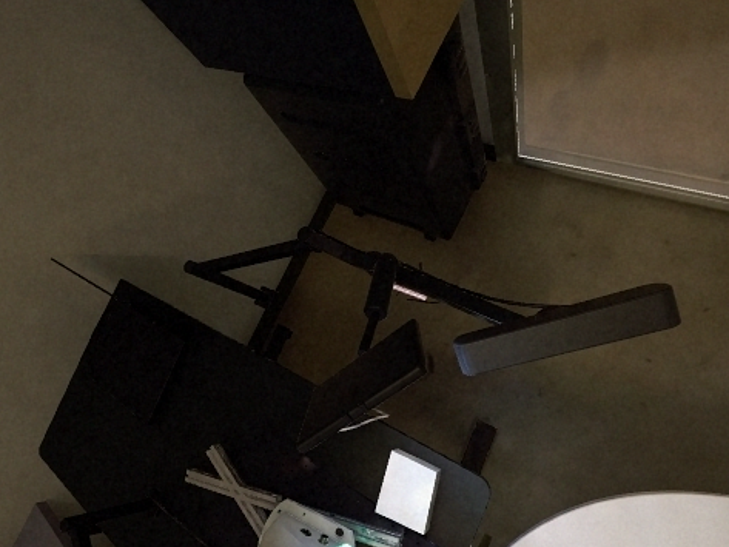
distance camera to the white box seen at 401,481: 69.2 centimeters.
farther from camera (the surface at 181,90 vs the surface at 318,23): The surface at 181,90.
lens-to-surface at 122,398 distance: 103.5 centimeters.
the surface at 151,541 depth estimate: 88.9 centimeters.
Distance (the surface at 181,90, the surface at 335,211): 95.3 centimeters.
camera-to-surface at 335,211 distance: 201.7 centimeters.
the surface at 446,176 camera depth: 137.8 centimeters.
